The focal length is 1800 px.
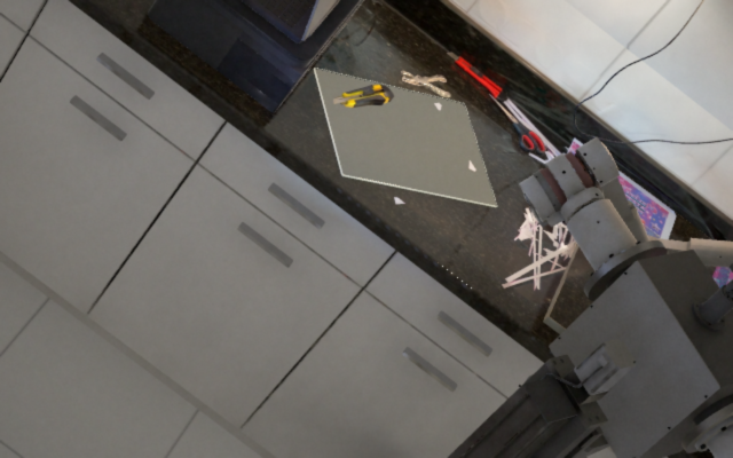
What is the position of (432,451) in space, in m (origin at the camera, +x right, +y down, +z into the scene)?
(0.149, 0.503, 4.070)

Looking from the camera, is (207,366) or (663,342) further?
(207,366)

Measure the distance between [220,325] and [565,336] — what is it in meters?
1.064

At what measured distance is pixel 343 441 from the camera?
4150 millimetres

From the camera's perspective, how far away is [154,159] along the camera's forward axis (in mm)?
3890

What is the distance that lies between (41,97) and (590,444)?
57.76 inches

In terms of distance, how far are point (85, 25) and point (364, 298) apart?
83.0 cm

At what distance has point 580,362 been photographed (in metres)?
3.262

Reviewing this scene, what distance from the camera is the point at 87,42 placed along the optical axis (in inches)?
148.84

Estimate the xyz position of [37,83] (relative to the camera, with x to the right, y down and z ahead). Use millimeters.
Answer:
(-711, -315, 3888)

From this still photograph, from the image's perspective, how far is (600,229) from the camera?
3.257 metres

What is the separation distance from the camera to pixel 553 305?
12.399ft

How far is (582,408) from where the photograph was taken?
3113 mm

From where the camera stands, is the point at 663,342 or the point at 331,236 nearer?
the point at 663,342

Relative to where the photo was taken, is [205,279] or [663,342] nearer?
[663,342]

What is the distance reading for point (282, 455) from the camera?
4.244 m

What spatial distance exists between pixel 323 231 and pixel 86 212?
0.577 meters
